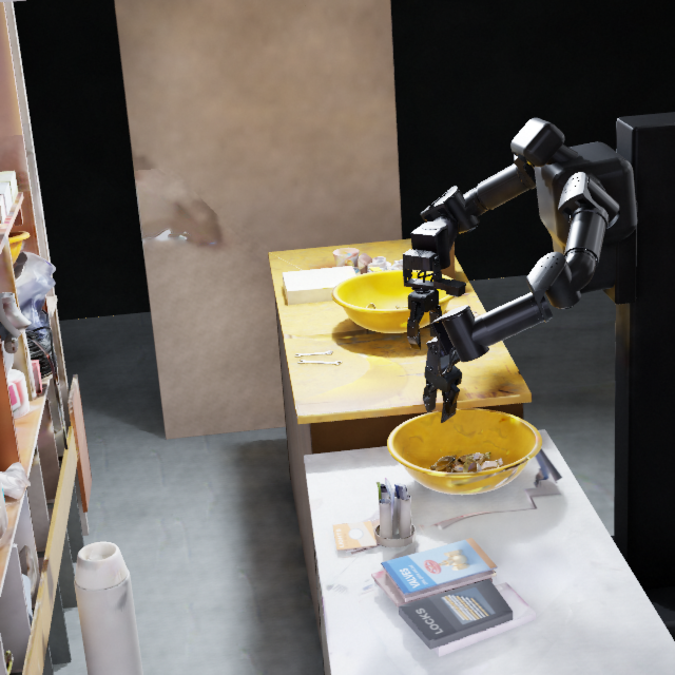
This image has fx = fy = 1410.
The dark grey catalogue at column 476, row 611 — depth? About 2.96 meters.
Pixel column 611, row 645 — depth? About 2.89 meters.
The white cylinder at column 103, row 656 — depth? About 3.81 meters.
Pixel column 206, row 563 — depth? About 4.90 meters.
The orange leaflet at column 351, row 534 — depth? About 3.36 meters.
